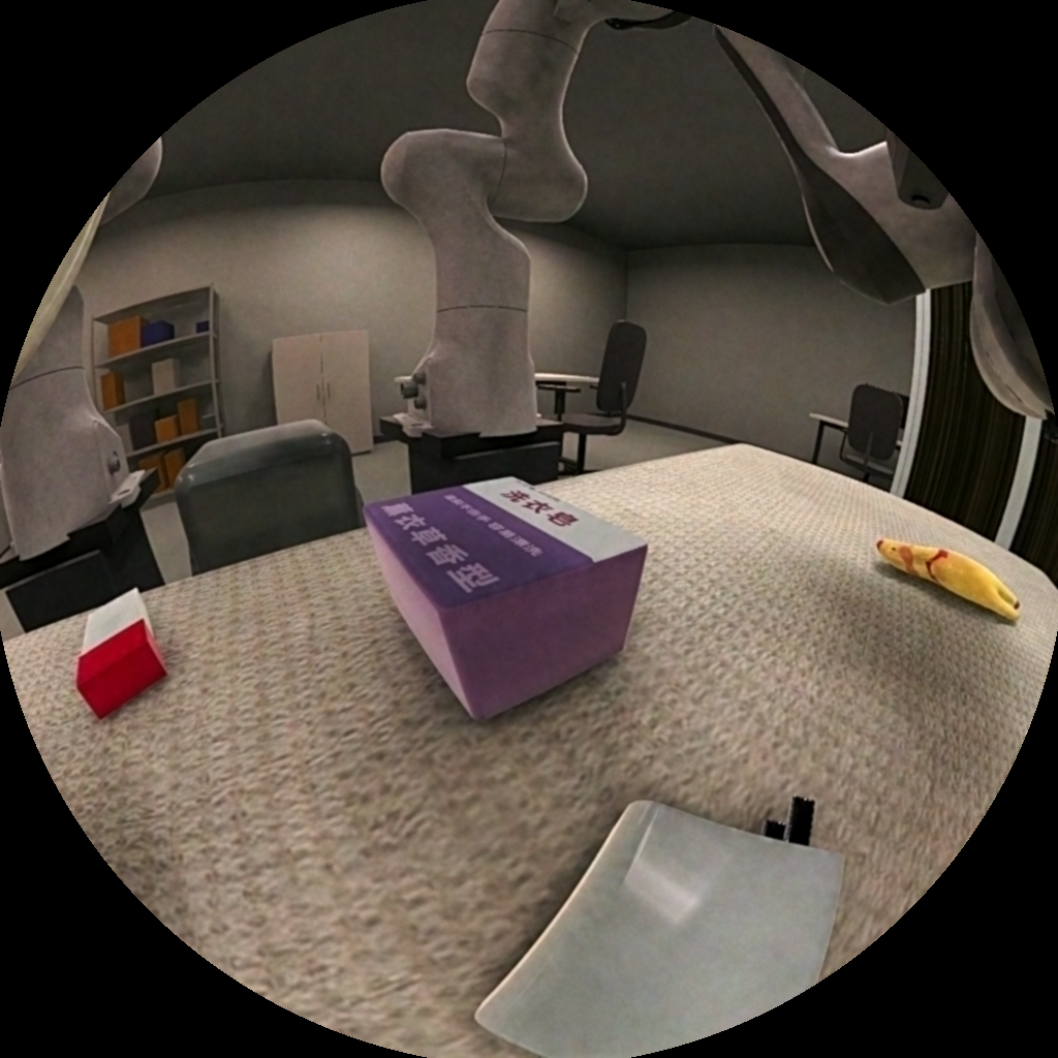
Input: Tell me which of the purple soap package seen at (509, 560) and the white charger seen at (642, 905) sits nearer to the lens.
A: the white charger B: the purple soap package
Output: A
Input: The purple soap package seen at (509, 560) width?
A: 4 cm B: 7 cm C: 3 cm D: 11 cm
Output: B
